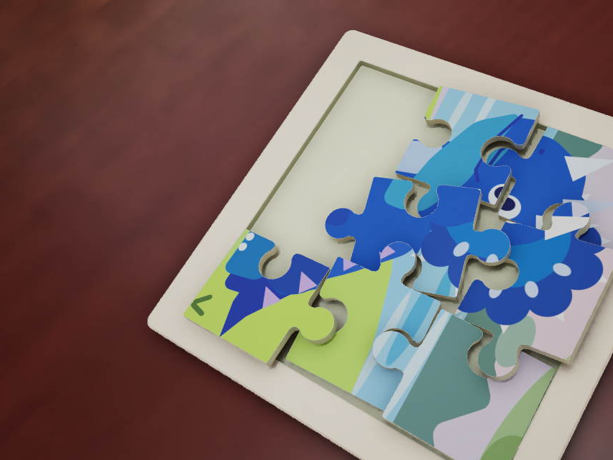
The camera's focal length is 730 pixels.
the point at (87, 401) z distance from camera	0.199 meters
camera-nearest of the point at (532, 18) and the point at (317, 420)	the point at (317, 420)
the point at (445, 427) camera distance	0.164 meters
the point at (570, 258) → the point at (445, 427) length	0.049 meters
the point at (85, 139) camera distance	0.241 meters
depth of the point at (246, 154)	0.222 meters
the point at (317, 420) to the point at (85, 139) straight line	0.125 meters
